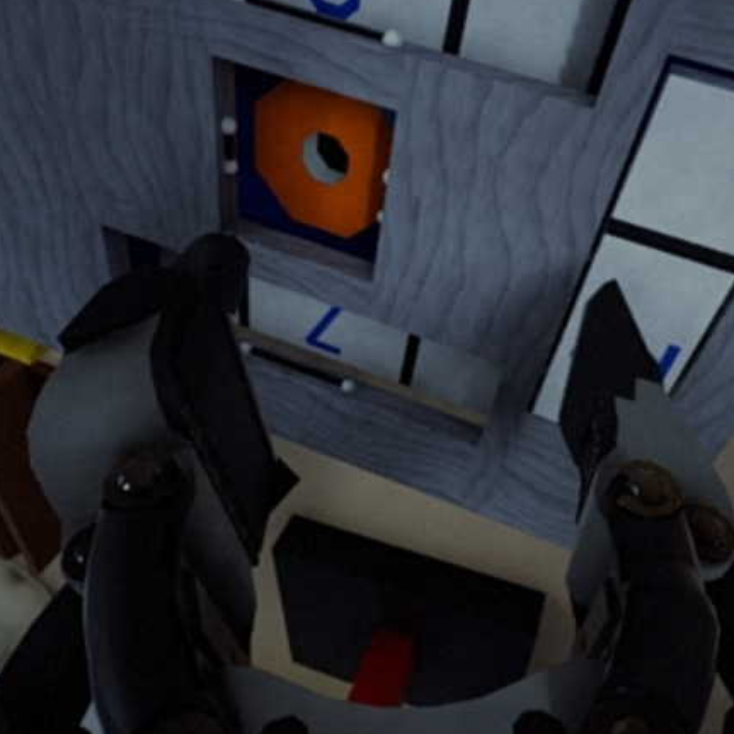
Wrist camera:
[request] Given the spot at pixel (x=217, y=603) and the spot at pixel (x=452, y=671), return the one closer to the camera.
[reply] That would be the spot at pixel (x=217, y=603).
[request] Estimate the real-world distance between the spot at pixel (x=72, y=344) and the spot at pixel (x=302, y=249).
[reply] Looks like 8.7cm.
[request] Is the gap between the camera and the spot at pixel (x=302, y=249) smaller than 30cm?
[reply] yes
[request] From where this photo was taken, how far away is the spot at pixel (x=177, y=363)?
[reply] Estimated at 8.9cm.
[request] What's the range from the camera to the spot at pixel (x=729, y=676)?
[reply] 8.2cm or so.
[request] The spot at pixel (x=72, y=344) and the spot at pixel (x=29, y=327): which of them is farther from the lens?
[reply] The spot at pixel (x=29, y=327) is farther.
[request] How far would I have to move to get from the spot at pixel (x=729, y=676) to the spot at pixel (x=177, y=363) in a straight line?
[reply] About 8.7cm apart.
